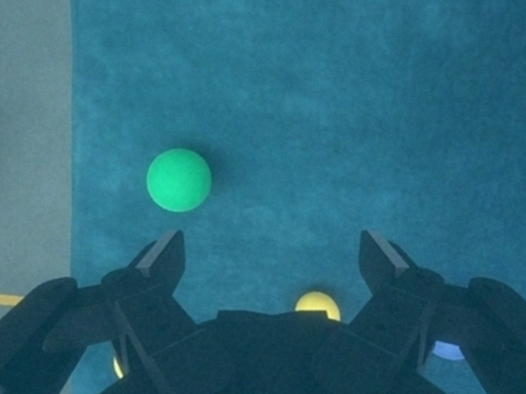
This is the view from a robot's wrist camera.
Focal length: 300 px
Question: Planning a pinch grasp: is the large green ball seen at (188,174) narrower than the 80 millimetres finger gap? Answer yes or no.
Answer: Yes

